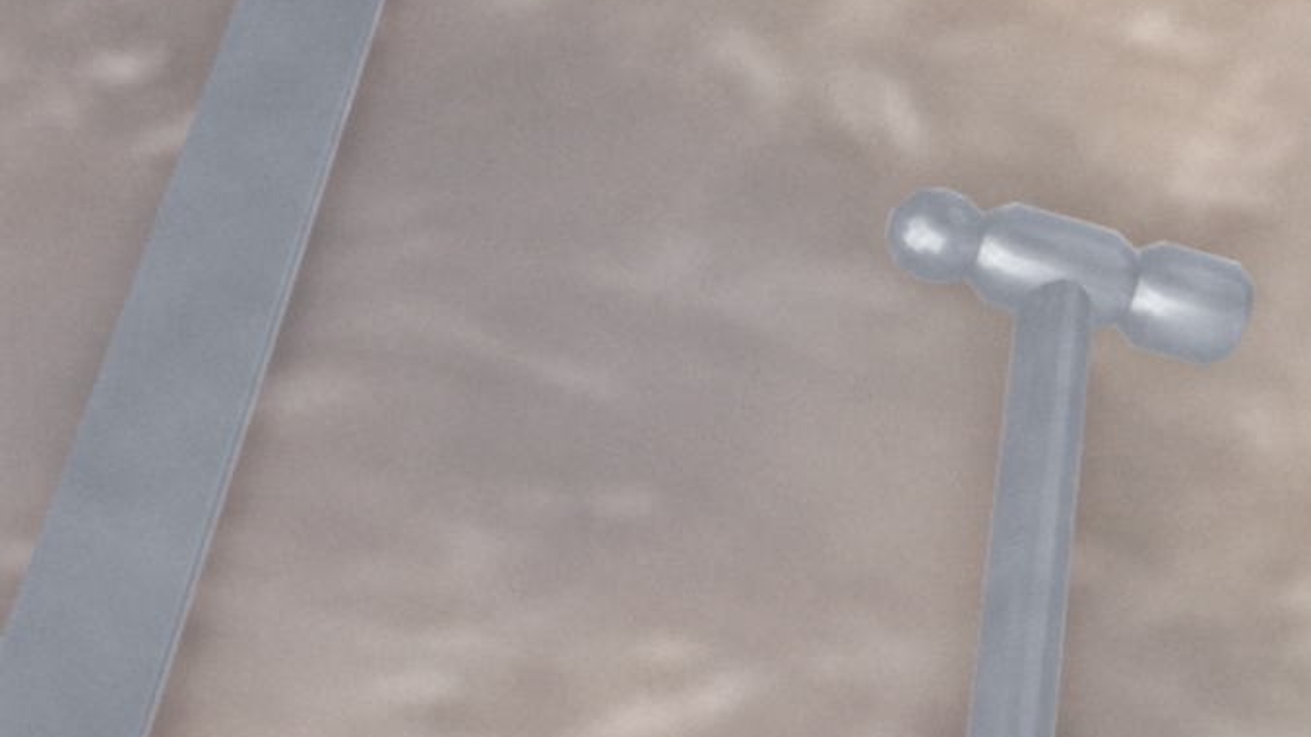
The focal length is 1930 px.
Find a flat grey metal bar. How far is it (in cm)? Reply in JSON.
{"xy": [280, 68], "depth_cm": 32.7}
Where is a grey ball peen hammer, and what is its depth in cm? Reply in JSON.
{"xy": [1046, 255], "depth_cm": 33.8}
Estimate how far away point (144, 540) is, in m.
0.286
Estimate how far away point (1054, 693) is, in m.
0.307
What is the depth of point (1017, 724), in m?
0.301
